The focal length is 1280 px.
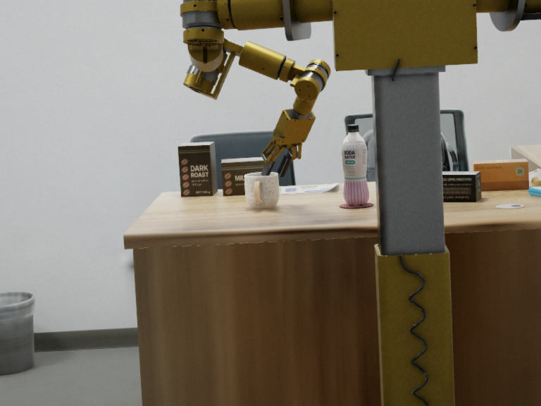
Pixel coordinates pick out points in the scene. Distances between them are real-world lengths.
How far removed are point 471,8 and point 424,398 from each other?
34.31 inches

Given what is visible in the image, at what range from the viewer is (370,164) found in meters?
4.500

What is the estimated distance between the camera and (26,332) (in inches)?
191.97

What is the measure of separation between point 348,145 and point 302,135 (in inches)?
4.90

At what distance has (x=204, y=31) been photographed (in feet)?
9.448

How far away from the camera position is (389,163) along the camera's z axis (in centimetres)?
282.2

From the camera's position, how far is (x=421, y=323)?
9.392ft

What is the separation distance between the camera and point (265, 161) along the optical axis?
3.427m

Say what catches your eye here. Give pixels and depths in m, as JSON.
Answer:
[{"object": "long orange box", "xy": [511, 173], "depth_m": 3.553}, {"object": "white mug", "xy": [264, 194], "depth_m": 3.448}, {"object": "drink bottle", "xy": [353, 165], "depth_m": 3.383}, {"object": "white printed sheet", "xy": [314, 188], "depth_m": 3.812}]

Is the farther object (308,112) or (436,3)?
(308,112)

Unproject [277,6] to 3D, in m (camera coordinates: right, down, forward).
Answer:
(0.015, -0.432, 2.825)

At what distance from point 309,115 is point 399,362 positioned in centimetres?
78.2

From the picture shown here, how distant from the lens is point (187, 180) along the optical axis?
12.413 feet

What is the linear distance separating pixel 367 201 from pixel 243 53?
1.751 feet

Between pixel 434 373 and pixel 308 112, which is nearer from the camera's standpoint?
pixel 434 373

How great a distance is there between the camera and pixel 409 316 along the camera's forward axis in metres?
2.861

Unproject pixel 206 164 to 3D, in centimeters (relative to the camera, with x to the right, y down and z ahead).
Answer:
(-18.7, -11.3, 377.0)
